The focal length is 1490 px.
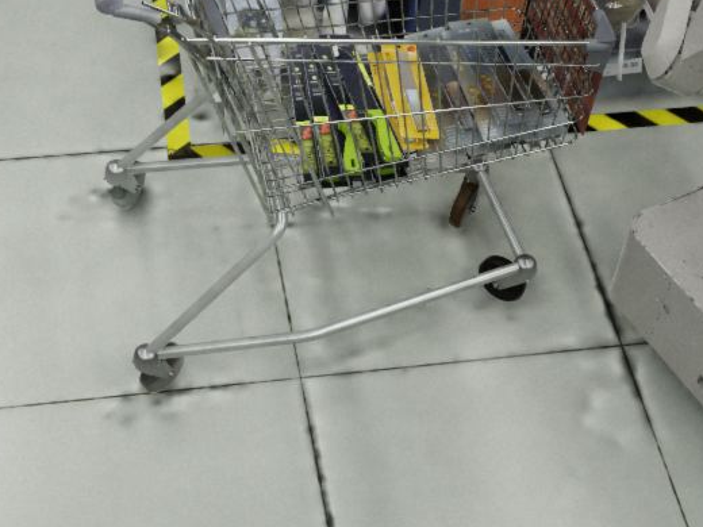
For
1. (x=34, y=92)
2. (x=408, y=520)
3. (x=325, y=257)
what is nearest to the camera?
(x=408, y=520)

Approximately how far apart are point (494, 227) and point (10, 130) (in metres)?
1.004

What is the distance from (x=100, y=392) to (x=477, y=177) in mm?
826

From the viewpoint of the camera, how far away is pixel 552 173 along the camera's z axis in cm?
306.6

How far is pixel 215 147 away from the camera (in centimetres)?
304.7

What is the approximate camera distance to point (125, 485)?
2.519 m

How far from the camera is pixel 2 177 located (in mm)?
2953

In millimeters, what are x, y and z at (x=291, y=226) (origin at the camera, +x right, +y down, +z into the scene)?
(-118, -73, 2923)

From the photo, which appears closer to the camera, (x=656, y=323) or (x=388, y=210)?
(x=656, y=323)

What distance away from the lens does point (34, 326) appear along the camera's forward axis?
2721 mm

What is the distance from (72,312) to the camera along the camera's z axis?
2748 mm

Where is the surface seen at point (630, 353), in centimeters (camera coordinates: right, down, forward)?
(51.8, 16.7, 277.8)

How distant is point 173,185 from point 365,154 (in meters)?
0.696

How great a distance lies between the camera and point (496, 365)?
2.738 metres

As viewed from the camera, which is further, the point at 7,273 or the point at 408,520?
the point at 7,273

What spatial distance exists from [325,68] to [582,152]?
0.801 metres

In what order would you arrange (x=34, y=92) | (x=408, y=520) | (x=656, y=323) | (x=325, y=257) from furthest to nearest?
(x=34, y=92)
(x=325, y=257)
(x=656, y=323)
(x=408, y=520)

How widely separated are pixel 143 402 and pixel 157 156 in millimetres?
605

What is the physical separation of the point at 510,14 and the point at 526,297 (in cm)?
58.9

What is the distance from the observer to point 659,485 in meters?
2.594

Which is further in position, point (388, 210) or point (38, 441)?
point (388, 210)

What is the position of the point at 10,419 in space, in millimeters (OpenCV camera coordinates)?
(-593, 271, 2588)

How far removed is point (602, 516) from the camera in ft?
8.352
